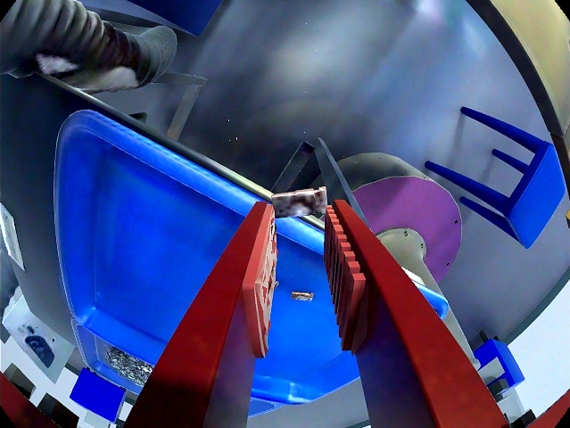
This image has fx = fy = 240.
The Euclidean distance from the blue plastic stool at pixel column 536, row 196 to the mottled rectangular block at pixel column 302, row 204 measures seventy-nine centimetres.
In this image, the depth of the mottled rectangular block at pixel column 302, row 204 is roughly seven centimetres.
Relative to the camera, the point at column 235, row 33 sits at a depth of sixty-three centimetres.
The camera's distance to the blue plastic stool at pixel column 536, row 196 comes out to forty centimetres.
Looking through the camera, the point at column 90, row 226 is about fifteen centimetres away.
